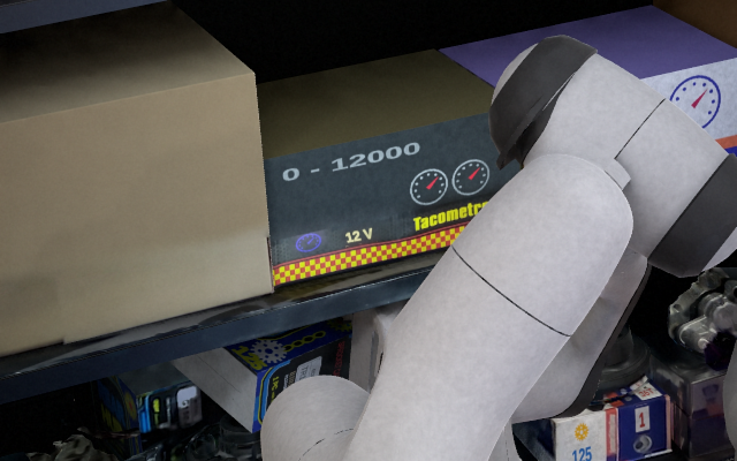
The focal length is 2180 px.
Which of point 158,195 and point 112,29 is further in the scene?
point 112,29

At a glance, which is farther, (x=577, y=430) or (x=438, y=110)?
(x=577, y=430)

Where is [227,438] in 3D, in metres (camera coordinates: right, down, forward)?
(-0.139, 0.205, 2.152)

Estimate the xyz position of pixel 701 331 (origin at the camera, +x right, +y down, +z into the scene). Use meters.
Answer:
(0.350, 0.106, 2.284)

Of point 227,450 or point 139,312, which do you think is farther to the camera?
point 227,450

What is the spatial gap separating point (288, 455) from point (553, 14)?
3.391 feet

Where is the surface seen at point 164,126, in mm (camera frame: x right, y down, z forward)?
(-180, -92, 1916)

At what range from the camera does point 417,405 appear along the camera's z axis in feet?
5.085

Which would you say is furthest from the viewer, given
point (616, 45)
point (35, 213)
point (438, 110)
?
point (616, 45)

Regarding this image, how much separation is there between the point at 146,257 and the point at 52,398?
32.5 centimetres

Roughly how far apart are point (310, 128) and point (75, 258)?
10.28 inches

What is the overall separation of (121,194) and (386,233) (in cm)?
26.9

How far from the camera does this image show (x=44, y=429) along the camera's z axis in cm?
222.6

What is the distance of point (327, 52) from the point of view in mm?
2415

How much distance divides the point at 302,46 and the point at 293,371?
1.458 ft

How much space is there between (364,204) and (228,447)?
0.300 metres

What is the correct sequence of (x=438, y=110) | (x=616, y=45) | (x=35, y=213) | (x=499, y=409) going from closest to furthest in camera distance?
(x=499, y=409) → (x=35, y=213) → (x=438, y=110) → (x=616, y=45)

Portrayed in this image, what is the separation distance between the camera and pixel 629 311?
193.3cm

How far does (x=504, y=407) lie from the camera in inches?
61.93

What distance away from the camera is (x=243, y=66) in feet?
6.389

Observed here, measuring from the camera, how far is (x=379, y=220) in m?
2.043

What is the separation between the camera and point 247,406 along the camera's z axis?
6.913ft

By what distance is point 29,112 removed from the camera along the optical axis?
187.6cm
